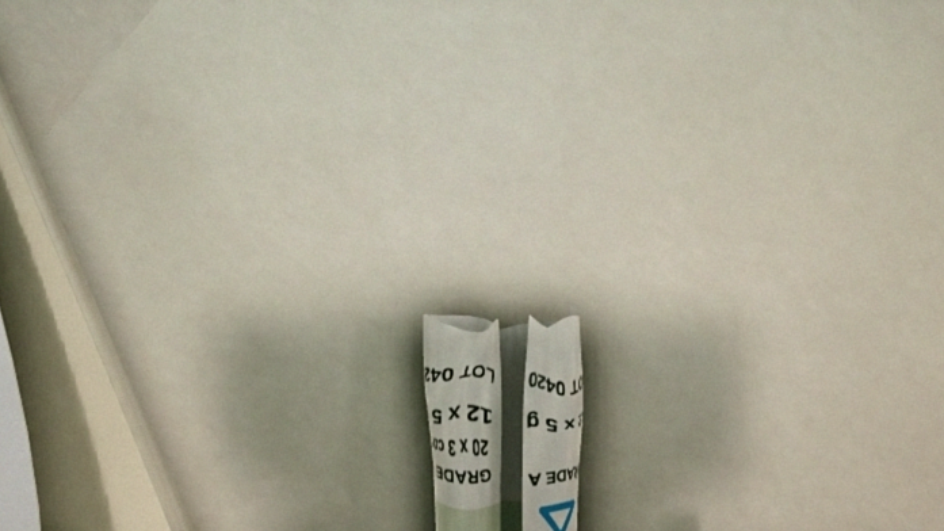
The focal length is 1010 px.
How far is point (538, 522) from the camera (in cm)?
17.7
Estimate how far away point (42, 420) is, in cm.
18.2
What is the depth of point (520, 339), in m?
0.184
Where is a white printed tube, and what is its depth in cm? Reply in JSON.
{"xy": [481, 428], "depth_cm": 17.8}
